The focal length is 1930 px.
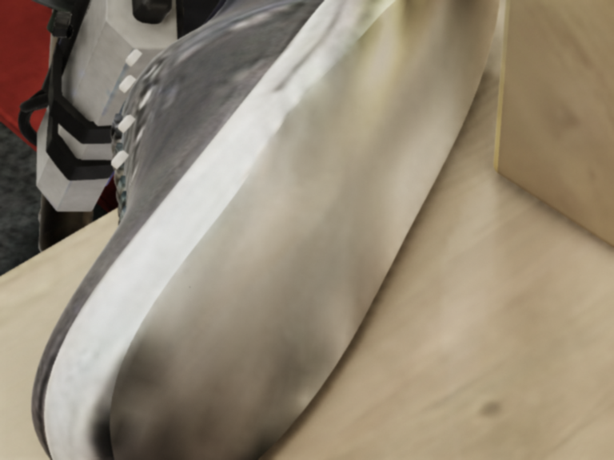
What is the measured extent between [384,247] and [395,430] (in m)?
0.058

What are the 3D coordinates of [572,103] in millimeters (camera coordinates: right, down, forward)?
(72, -34, 524)

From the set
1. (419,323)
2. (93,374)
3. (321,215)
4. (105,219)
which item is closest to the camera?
(93,374)

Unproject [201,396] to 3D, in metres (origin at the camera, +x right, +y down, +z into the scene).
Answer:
(-0.025, 0.040, 0.459)

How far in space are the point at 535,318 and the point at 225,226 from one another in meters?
0.123

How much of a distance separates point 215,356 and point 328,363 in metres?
0.052

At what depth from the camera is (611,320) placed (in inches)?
20.64

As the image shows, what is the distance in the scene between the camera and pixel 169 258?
1.404ft

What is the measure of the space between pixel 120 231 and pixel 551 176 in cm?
15.3

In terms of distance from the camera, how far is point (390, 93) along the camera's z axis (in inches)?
20.50

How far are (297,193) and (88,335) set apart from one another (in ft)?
0.234

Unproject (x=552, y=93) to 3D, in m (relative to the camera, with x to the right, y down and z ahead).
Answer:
(0.067, -0.037, 0.528)

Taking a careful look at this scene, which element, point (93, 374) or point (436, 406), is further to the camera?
point (436, 406)

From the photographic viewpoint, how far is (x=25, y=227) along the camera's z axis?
6.094ft

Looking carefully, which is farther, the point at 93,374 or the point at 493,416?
the point at 493,416

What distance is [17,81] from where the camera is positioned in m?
2.007

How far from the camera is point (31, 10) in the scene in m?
2.099

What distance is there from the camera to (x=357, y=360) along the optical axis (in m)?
0.515

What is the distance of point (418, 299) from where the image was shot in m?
0.532

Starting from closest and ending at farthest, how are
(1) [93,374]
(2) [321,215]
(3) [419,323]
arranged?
(1) [93,374], (2) [321,215], (3) [419,323]

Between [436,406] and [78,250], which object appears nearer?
[436,406]

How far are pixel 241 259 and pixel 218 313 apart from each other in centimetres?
1.4

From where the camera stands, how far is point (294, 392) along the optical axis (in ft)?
1.617
